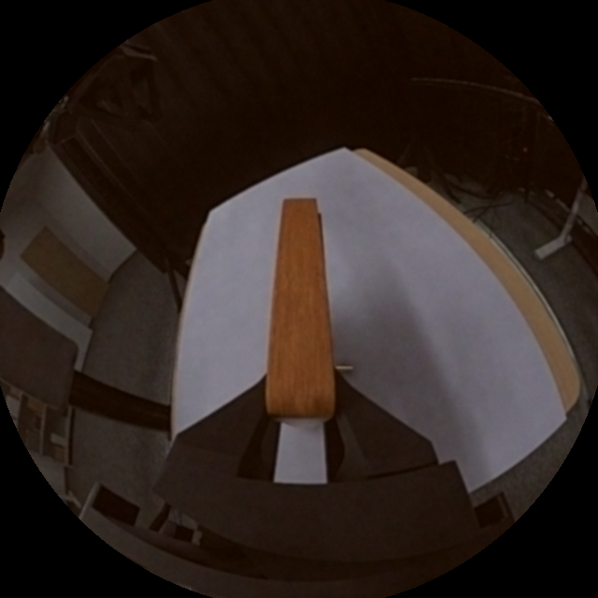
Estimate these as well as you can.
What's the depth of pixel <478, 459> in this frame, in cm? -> Estimated at 10.7 cm.
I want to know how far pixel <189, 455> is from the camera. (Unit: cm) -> Close to 3.4 cm.
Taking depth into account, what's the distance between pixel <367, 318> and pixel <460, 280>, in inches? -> Roughly 5.1 in.
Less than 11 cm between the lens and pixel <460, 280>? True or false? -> false
